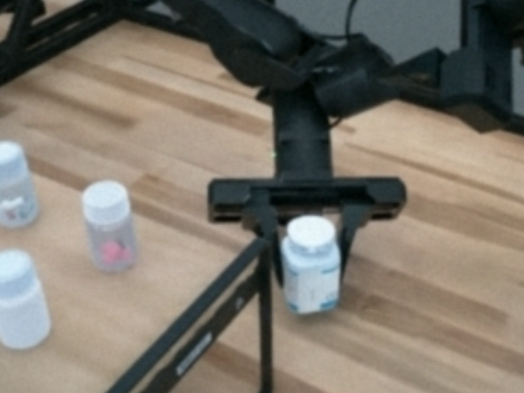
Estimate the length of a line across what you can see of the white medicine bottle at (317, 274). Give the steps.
Physical span: about 4.8 cm
Endpoints: (284, 274), (338, 274)
Span in pixels = 338 - 284 = 54 px
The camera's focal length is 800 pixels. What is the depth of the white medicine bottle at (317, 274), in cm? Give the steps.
Depth = focal length * physical span / span in pixels = 800 * 4.8 / 54 = 71.1 cm
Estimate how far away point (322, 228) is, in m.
0.71
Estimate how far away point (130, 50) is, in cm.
119.5
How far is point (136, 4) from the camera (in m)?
1.29
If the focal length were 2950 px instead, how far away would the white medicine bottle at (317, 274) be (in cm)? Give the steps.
Depth = focal length * physical span / span in pixels = 2950 * 4.8 / 54 = 262.2 cm
